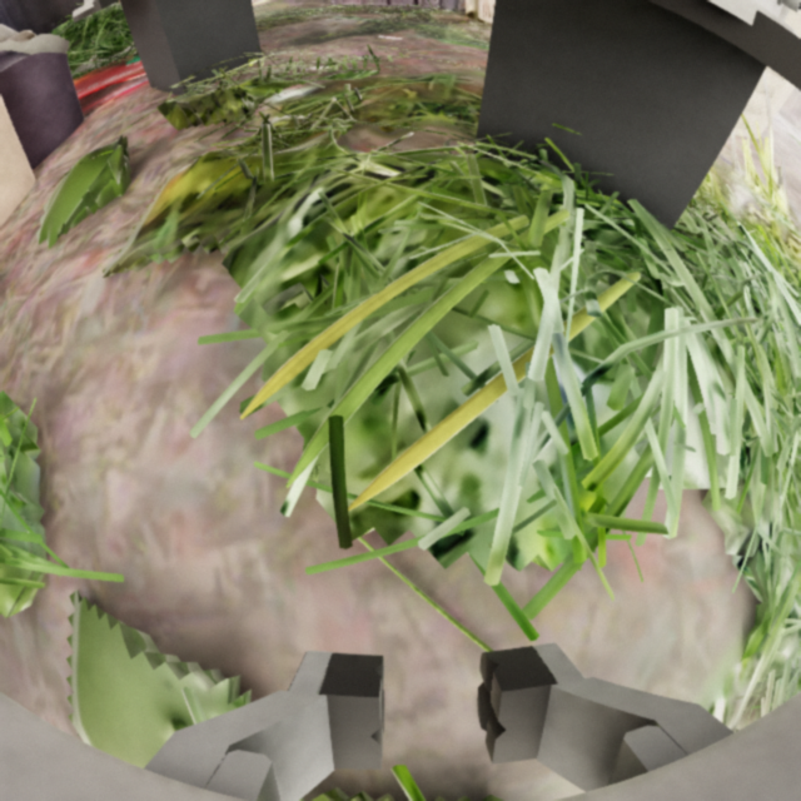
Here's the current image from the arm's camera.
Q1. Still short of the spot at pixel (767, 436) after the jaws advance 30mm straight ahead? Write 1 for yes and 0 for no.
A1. 1

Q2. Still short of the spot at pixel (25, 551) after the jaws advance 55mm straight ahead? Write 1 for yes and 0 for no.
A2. 1

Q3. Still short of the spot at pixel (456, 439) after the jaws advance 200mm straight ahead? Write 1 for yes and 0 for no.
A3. 0

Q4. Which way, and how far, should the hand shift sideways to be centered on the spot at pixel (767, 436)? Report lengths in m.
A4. 0.15m right

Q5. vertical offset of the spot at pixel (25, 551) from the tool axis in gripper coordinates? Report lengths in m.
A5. 0.02m down

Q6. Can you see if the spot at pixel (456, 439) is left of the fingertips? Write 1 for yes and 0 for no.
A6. 0

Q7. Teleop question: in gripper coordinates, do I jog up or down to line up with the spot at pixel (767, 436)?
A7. up

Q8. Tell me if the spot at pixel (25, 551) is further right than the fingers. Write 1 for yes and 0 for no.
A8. 0

